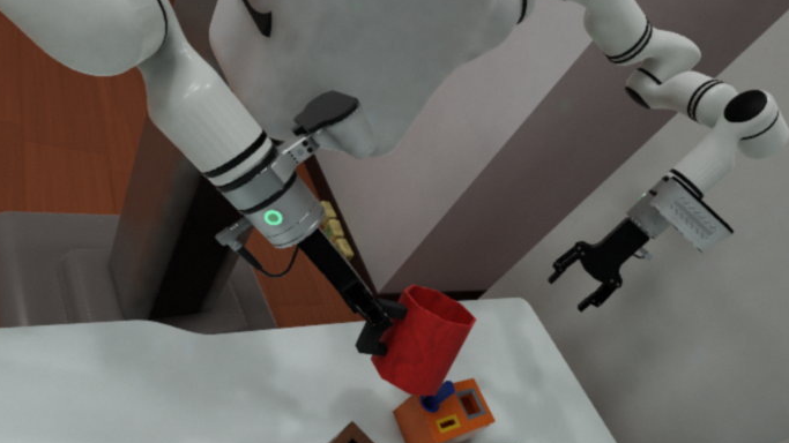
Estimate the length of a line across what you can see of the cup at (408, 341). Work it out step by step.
Physical size ≈ 13.2 cm
Opposite edges: (388, 381), (436, 290)
Size in the image = √((436 - 388)² + (381 - 290)²) = 103 px
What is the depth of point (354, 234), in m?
1.864
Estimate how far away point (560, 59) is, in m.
1.201
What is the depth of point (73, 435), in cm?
39.6
